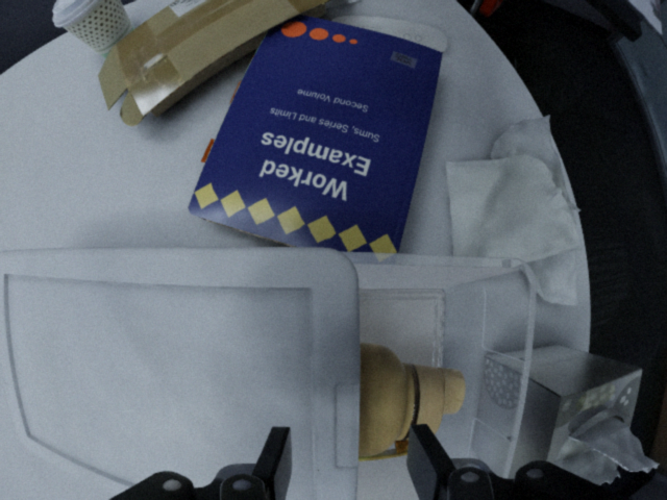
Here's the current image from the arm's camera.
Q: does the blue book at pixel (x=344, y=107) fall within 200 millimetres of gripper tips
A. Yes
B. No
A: B
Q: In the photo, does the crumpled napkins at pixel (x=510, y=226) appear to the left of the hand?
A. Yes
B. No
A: B
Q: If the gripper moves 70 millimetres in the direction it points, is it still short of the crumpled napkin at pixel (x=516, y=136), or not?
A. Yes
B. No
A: A
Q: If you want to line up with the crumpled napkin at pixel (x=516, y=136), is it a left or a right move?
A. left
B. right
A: B
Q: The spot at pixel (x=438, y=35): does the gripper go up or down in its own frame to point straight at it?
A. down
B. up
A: B
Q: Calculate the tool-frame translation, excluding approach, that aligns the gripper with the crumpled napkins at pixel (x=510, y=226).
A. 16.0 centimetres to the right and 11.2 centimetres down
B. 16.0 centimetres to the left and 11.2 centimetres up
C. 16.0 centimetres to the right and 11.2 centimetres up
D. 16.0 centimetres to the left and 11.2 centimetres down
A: C
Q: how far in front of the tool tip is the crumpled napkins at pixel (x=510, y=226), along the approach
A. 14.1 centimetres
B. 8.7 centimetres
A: A
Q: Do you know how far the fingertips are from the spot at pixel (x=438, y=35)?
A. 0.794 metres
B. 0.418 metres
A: B
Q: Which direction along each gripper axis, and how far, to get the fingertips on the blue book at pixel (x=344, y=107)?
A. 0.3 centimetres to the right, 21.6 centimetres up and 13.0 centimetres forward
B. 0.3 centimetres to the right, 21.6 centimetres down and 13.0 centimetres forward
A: A
